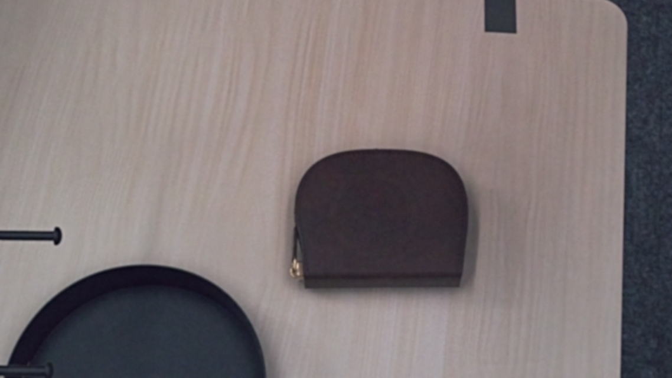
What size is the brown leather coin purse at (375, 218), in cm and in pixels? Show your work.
Actual size ≈ 10.9 cm
Endpoints: (294, 219), (468, 217)
Apparent size = √((468 − 294)² + (219 − 217)²) = 174 px
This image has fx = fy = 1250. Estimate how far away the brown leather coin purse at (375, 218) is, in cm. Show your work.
Distance = focal length × actual size ÷ apparent size = 1250 × 10.9 ÷ 174 = 78.3 cm
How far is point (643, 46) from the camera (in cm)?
170.8
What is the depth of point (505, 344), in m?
0.770
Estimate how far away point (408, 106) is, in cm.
85.4
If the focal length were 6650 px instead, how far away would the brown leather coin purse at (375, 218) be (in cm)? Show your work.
Distance = focal length × actual size ÷ apparent size = 6650 × 10.9 ÷ 174 = 416.6 cm
